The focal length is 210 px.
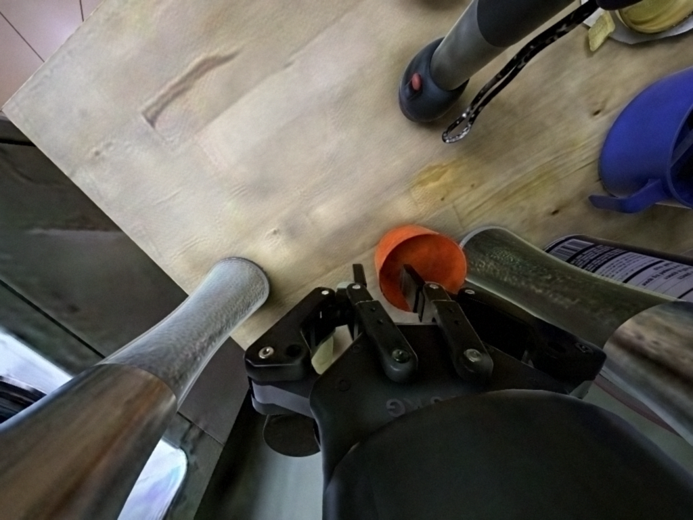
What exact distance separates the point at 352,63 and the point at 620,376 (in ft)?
0.817

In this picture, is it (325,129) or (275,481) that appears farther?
(275,481)

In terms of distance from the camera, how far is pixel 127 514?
31.0 cm

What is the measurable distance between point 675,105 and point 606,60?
6.0 centimetres

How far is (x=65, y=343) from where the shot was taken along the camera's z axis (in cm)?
27.5

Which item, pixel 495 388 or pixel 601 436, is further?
pixel 495 388

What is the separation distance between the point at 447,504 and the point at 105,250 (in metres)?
0.557

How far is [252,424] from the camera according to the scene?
0.532 meters

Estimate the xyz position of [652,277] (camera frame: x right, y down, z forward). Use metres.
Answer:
(0.211, 0.012, 0.146)

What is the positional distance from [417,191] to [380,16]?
0.129 m

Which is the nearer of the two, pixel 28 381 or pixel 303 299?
pixel 303 299

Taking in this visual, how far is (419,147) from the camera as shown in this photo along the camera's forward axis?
187 mm

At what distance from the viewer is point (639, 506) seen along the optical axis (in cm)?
2.5

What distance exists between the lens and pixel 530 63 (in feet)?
0.550

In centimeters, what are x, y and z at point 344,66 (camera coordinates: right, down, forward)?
(-0.2, -15.0, 16.5)

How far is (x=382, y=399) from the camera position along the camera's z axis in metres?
0.064

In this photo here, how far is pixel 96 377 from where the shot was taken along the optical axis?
93 millimetres

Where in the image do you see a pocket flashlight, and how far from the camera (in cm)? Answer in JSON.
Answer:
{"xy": [470, 52], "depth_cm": 9.7}
